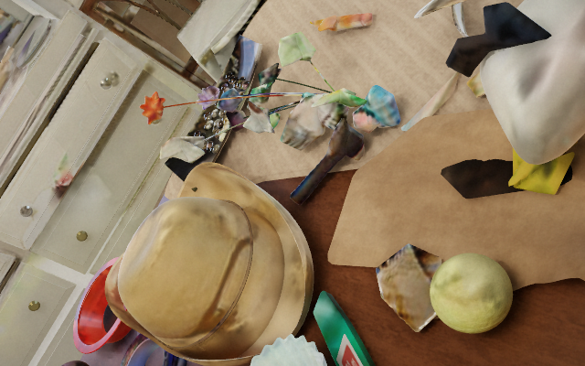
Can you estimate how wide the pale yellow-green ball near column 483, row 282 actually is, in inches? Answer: 2.5 inches
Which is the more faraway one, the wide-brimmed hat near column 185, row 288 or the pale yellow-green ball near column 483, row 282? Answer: The wide-brimmed hat
